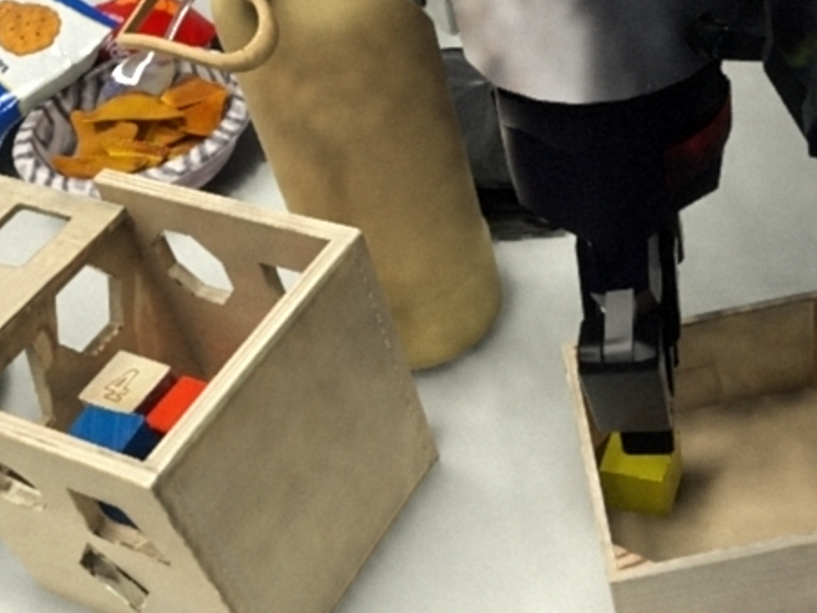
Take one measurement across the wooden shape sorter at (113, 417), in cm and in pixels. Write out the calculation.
Actual size ≈ 19.5 cm
Opposite edges: (41, 588), (208, 194)
Apparent size = √((208 - 41)² + (588 - 194)²) = 428 px
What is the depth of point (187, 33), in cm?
84.0
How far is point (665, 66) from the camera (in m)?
0.349
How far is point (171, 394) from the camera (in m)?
0.522
